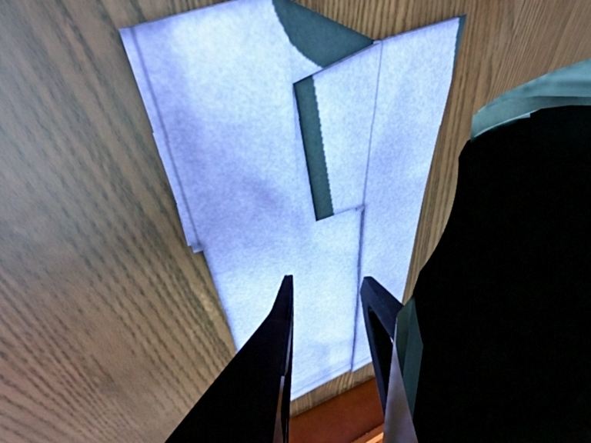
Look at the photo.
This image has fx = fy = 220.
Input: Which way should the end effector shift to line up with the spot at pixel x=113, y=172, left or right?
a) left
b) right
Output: a
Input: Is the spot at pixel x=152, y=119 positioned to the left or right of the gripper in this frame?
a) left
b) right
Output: a
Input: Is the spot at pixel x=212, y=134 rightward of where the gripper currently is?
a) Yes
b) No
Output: b
